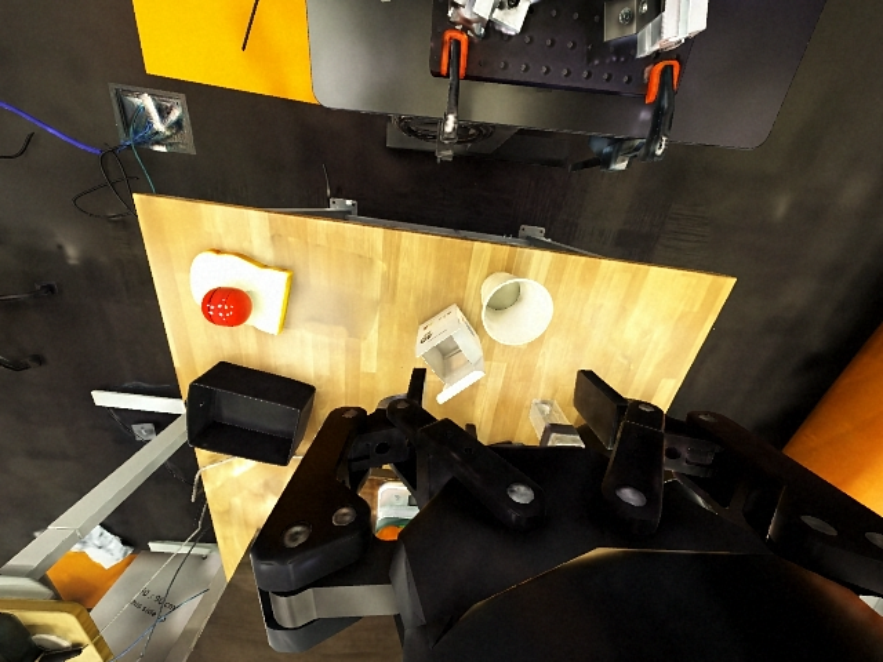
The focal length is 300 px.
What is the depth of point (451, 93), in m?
0.34
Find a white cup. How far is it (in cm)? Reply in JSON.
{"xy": [504, 312], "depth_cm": 47.0}
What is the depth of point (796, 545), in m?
0.07
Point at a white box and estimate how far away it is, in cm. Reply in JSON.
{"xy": [455, 362], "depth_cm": 47.4}
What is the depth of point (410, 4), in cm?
33.6
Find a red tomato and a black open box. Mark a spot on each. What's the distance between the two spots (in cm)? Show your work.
Red tomato: at (218, 295), depth ≈ 40.0 cm
Black open box: at (236, 396), depth ≈ 52.9 cm
Gap in the image plane ≈ 17.6 cm
Depth gap = 52.9 - 40.0 = 12.9 cm
Straight-line distance = sqrt(gap in the image plane^2 + depth gap^2) = sqrt(17.6^2 + 12.9^2) = 21.8 cm
